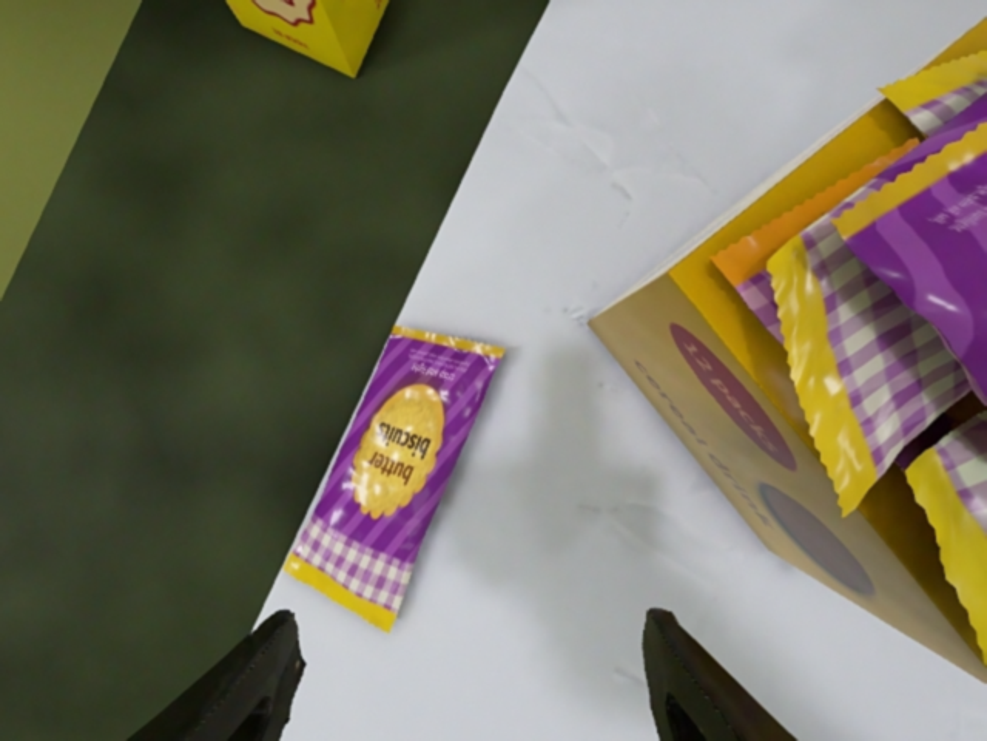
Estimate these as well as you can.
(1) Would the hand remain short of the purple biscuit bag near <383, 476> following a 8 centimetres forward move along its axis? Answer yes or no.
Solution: yes
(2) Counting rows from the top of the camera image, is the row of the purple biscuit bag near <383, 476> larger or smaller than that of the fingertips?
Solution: smaller
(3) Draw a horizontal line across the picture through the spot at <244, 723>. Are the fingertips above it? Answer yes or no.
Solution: yes
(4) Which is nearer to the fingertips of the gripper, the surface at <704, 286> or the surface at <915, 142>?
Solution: the surface at <704, 286>
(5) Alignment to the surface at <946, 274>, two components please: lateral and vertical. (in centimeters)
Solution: right 10.8 centimetres and up 7.5 centimetres
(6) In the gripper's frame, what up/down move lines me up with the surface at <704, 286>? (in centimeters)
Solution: up 6.5 centimetres
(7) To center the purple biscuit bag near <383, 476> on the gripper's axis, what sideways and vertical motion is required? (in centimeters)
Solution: left 6.1 centimetres and down 5.9 centimetres
